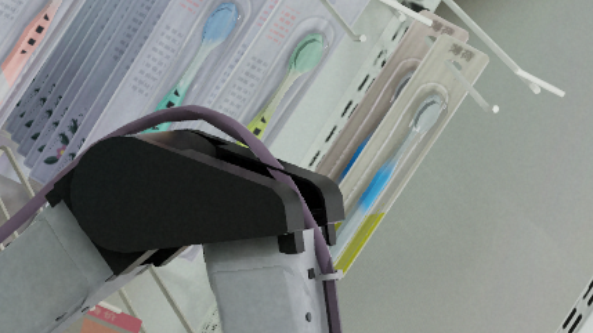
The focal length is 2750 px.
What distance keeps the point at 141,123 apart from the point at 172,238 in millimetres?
112

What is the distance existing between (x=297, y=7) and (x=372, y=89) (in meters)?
0.127

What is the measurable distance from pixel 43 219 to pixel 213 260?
0.104m

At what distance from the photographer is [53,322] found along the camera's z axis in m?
1.520

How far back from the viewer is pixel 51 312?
1.514 meters

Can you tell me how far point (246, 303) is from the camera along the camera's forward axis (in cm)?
146.7

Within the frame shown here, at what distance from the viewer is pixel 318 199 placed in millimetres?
1517

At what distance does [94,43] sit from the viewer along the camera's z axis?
1.934m

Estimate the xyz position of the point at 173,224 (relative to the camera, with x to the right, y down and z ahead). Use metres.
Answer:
(-0.065, 0.031, 1.462)

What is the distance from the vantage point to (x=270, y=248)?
1456 mm

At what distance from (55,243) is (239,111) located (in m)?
0.425

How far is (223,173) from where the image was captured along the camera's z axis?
57.08 inches

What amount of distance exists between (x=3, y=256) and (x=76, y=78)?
1.357 ft

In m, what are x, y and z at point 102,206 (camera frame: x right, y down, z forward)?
(-0.104, 0.022, 1.476)

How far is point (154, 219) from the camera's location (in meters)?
1.465

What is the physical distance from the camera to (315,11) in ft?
6.201

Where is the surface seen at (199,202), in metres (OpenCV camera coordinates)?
(-0.051, 0.019, 1.456)

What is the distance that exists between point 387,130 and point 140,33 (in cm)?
20.6
